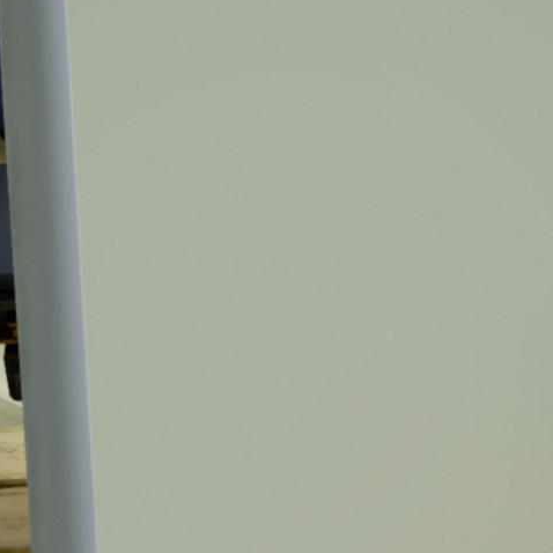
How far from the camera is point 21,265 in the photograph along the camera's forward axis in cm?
70.8

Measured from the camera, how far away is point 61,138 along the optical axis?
701 millimetres

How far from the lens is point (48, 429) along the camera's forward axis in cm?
71.6

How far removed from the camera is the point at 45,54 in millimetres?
694

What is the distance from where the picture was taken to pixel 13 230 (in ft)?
2.325

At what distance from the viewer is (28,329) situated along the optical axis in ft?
2.333
